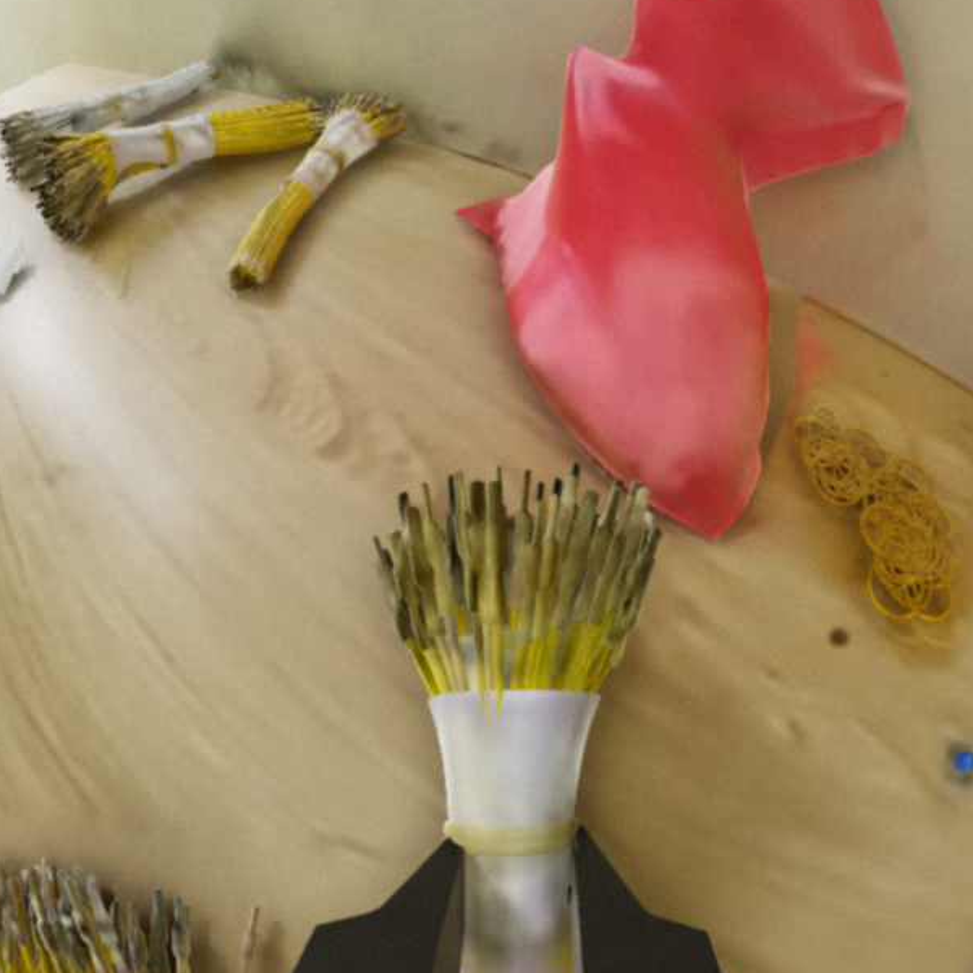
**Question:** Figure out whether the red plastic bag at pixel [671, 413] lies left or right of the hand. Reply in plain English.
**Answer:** The red plastic bag at pixel [671, 413]? right.

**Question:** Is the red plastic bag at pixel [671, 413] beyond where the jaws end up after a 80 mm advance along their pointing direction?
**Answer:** no

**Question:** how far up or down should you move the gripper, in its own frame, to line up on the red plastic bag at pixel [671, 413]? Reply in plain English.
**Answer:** 67 mm up in the tool frame.

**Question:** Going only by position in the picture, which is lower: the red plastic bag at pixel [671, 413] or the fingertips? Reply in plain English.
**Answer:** The fingertips are lower in the picture.

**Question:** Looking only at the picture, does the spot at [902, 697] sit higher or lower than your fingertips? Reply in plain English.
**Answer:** In the picture, the spot at [902, 697] appears higher than the fingertips.

